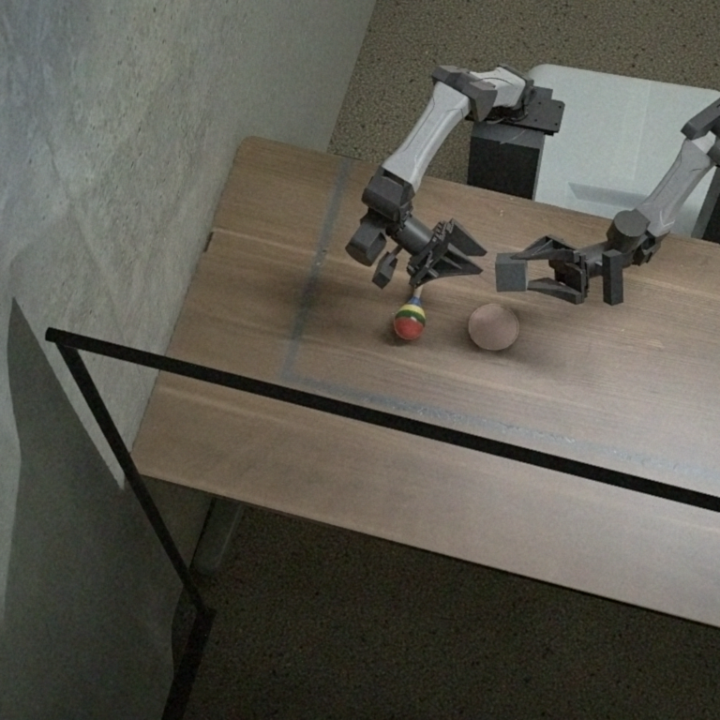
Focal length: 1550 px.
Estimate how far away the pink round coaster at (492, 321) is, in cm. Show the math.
True size ≈ 9.4 cm
Edge pixels: (476, 310), (510, 344)
Size in pixels = √((510 - 476)² + (344 - 310)²) = 48 px
Distance = focal length · true size / size in pixels = 1550 · 9.4 / 48 = 303.5 cm
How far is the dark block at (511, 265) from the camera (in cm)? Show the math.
True size ≈ 7.1 cm
Edge pixels: (511, 252), (512, 291)
Size in pixels = √((512 - 511)² + (291 - 252)²) = 39 px
Distance = focal length · true size / size in pixels = 1550 · 7.1 / 39 = 282.2 cm
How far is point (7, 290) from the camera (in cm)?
202.2
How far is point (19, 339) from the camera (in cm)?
211.3
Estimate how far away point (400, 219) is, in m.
2.639
